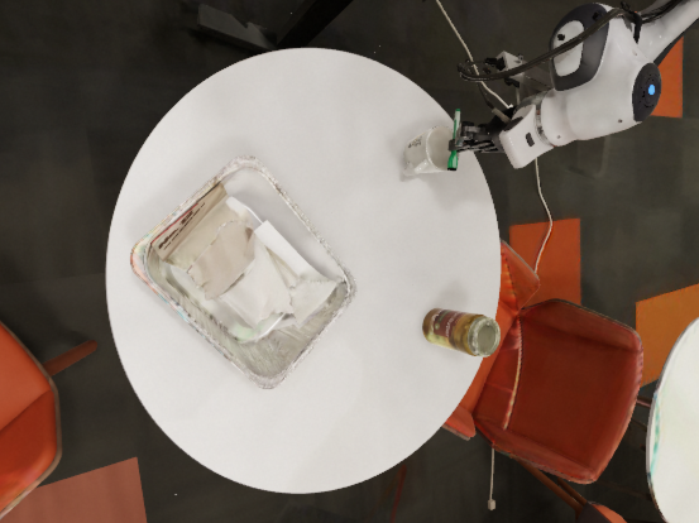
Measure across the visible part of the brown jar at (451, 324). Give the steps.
Real size: about 8.6 cm
Edges: (447, 348), (454, 309)
Size in the image = sqrt((454 - 447)^2 + (348 - 309)^2) = 40 px
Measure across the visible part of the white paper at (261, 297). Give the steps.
Real size: about 16.6 cm
Edges: (239, 324), (299, 254)
Size in the image = sqrt((299 - 239)^2 + (324 - 254)^2) = 92 px
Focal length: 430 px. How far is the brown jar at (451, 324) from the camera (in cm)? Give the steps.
Distance = focal length * real size / size in the image = 430 * 8.6 / 40 = 92.5 cm
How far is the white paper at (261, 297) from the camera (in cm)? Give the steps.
Distance = focal length * real size / size in the image = 430 * 16.6 / 92 = 77.6 cm
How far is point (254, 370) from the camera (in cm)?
71.9
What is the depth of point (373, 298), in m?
0.938
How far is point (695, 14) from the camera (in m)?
0.577
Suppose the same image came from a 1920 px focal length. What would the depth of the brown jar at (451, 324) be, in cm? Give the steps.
Distance = focal length * real size / size in the image = 1920 * 8.6 / 40 = 412.8 cm
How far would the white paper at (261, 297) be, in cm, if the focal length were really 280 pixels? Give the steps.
Distance = focal length * real size / size in the image = 280 * 16.6 / 92 = 50.5 cm
